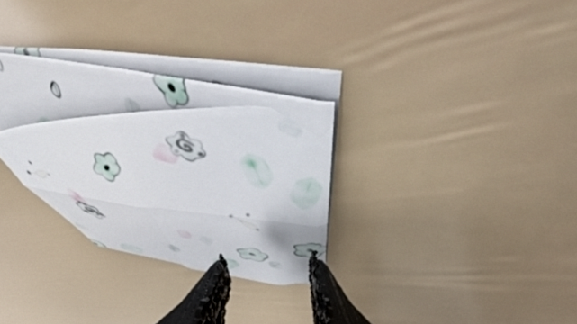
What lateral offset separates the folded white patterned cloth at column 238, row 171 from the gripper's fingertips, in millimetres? Around 15 mm left.
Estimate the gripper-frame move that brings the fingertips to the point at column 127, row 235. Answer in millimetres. Move the gripper 96 mm left, 39 mm down and 62 mm forward.
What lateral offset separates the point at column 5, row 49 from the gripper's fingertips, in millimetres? Around 125 mm left.
